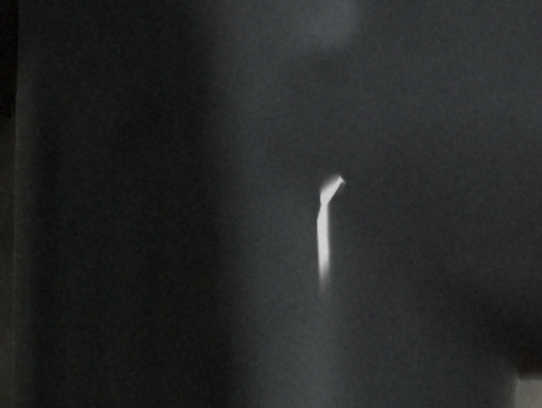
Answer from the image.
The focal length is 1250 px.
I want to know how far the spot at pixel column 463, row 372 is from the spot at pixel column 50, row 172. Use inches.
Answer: 1
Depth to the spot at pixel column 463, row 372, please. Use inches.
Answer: 3
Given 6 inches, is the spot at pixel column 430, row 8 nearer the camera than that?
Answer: Yes.
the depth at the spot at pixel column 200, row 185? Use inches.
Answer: 3
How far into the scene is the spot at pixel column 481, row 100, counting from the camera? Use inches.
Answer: 3
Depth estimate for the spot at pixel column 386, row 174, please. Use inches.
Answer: 3
